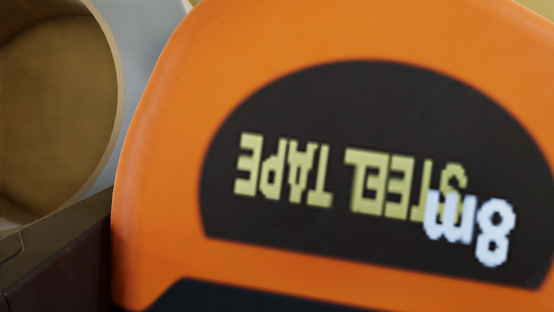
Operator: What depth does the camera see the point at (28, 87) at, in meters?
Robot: 0.208 m
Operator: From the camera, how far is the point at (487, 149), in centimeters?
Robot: 7.5 cm
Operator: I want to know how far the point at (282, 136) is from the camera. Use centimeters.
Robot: 7.7 cm
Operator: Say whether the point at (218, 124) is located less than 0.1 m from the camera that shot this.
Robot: yes
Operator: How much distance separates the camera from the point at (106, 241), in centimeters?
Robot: 8.3 cm
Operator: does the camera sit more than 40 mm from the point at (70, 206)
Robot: yes
